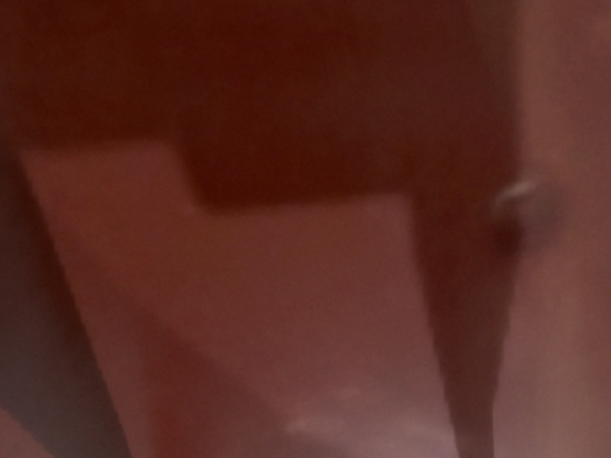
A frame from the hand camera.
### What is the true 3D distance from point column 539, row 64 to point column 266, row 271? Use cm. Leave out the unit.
6.5

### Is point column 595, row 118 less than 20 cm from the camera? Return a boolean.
true

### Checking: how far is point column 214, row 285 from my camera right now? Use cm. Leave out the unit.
13.2

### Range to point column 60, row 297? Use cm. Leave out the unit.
13.2

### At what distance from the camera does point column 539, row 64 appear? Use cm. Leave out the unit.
12.2

